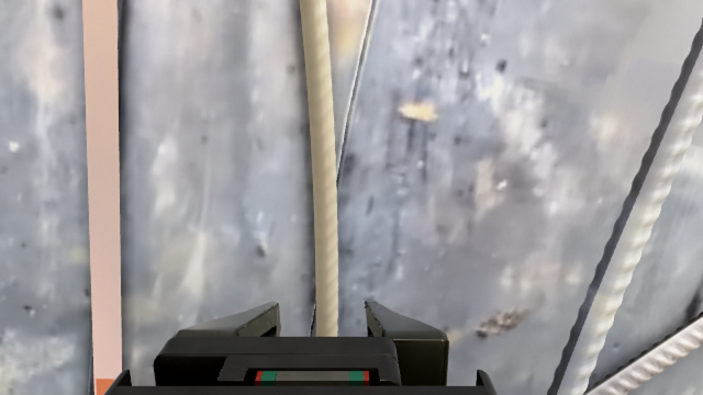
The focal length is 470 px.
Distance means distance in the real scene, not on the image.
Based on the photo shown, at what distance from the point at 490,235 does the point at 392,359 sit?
129mm

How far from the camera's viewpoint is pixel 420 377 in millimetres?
144

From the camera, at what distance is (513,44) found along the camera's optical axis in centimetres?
21.7

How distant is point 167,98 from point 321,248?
0.095 meters

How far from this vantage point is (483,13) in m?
0.212

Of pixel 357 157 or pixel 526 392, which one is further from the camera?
pixel 526 392

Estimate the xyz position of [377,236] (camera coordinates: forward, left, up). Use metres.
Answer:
(0.234, -0.013, -0.019)

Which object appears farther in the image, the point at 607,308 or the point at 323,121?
the point at 323,121

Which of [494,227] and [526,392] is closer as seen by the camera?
[494,227]

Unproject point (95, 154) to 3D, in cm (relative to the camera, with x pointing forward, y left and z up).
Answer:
(19.9, 10.8, 1.8)

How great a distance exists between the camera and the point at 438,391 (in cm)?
11.7

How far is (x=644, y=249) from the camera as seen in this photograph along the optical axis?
0.252m

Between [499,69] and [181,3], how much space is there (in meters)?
0.143

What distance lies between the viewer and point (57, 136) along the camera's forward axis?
0.204 m

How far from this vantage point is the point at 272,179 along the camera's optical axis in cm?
22.0

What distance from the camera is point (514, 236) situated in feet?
0.794

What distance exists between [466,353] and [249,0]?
0.679 feet
